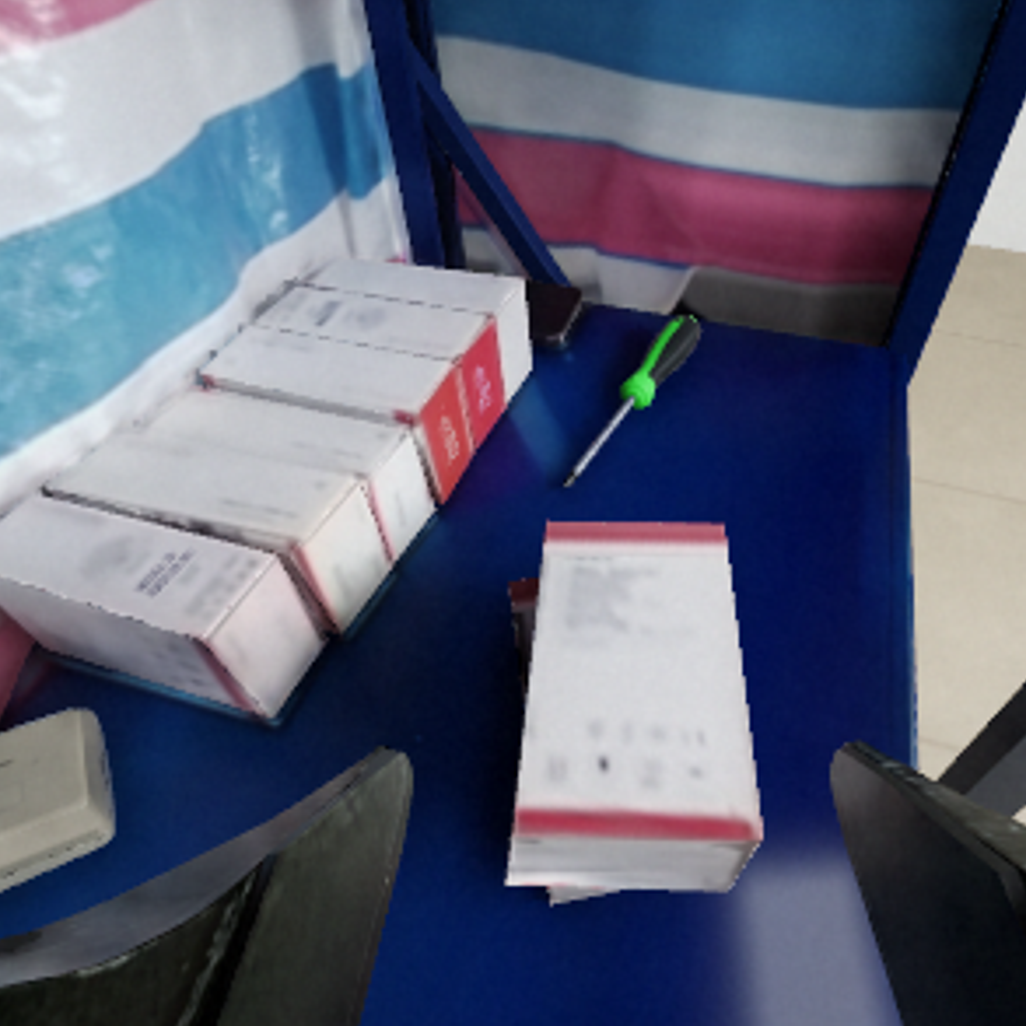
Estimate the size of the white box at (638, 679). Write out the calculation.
True size: about 12.8 cm
Edge pixels: (633, 888), (643, 522)
Apparent size = sqrt((643 - 633)^2 + (888 - 522)^2) = 366 px
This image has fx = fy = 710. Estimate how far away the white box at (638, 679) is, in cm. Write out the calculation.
Distance from the camera = focal length * true size / apparent size = 710 * 12.8 / 366 = 24.8 cm
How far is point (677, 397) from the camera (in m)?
0.483
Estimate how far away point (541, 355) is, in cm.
51.3
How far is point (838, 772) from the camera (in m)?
0.141
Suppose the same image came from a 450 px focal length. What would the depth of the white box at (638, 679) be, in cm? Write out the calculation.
Distance from the camera = focal length * true size / apparent size = 450 * 12.8 / 366 = 15.7 cm
